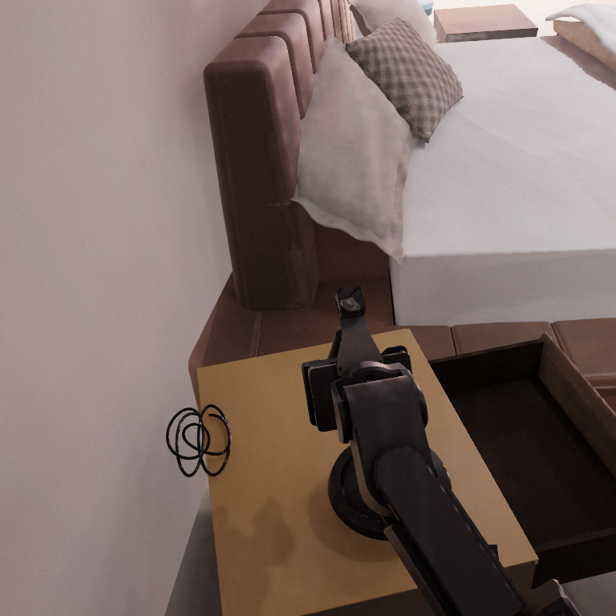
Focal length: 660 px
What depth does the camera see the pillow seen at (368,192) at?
1.44 m
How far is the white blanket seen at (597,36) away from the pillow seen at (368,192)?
1.32 m
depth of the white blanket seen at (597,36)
2.21 m
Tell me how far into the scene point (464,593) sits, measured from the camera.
0.48 m
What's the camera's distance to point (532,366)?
1.30 m
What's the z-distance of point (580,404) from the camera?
1.17 m
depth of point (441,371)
1.25 m
